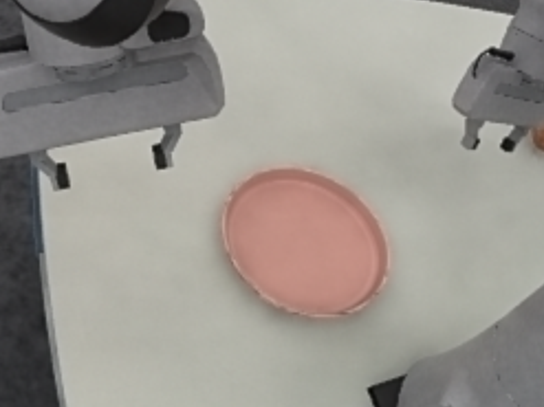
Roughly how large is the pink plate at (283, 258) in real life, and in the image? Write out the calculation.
True span ≈ 20.0 cm
Edge pixels: (242, 180), (367, 305)
Span in pixels = √((367 − 242)² + (305 − 180)²) = 177 px
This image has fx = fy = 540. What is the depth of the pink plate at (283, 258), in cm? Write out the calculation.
Depth = focal length × true span / span in pixels = 540 × 20.0 / 177 = 61.0 cm
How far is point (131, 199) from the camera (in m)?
0.58
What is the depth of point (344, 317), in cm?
55.3
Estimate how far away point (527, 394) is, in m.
0.35
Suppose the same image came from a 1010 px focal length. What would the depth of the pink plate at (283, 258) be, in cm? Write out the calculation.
Depth = focal length × true span / span in pixels = 1010 × 20.0 / 177 = 114.1 cm
